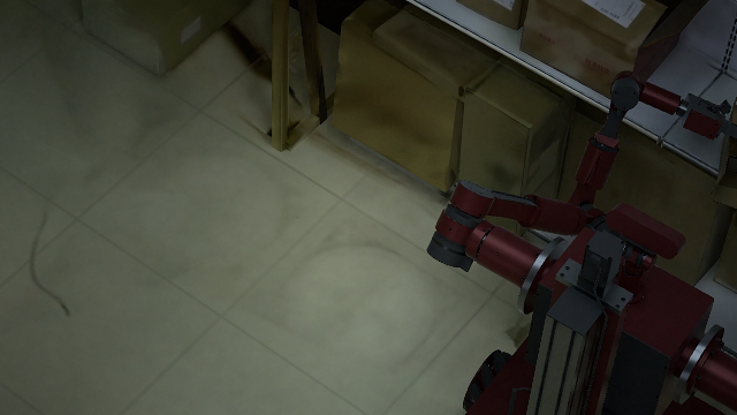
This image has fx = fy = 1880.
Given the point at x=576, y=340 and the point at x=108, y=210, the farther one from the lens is the point at x=108, y=210.
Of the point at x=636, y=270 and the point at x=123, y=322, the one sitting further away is the point at x=123, y=322.
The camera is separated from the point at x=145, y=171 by 17ft.
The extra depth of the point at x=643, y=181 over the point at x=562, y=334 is 4ft.
